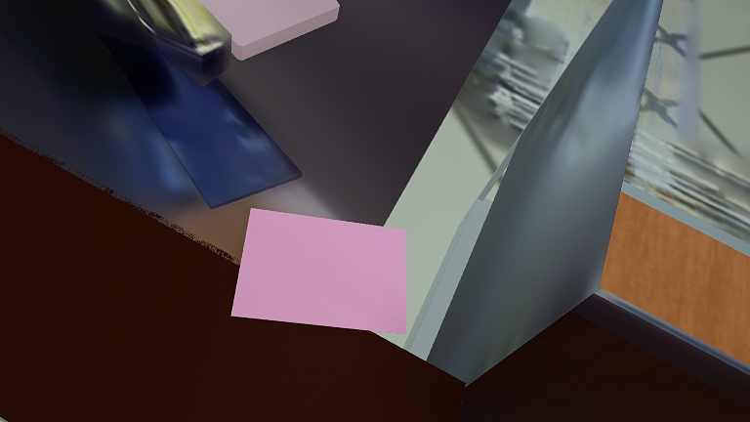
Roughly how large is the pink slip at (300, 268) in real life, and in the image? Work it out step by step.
Real span ≈ 14.0 cm
Edge pixels: (241, 262), (406, 280)
Span in pixels = sqrt((406 - 241)^2 + (280 - 262)^2) = 166 px
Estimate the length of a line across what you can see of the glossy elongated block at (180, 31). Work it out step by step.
Real span ≈ 6.2 cm
Edge pixels: (161, 50), (206, 7)
Span in pixels = sqrt((206 - 161)^2 + (50 - 7)^2) = 62 px
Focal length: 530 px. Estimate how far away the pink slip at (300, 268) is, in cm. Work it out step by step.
Distance = focal length * real span / span in pixels = 530 * 14.0 / 166 = 44.7 cm
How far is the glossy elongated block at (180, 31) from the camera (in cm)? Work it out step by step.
Distance = focal length * real span / span in pixels = 530 * 6.2 / 62 = 53.0 cm
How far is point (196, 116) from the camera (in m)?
0.500
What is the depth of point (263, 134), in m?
0.507
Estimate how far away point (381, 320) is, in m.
0.435
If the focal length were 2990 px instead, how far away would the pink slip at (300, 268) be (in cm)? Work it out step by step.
Distance = focal length * real span / span in pixels = 2990 * 14.0 / 166 = 252.2 cm
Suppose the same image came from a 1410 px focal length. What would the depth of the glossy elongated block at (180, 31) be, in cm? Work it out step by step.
Distance = focal length * real span / span in pixels = 1410 * 6.2 / 62 = 141.0 cm
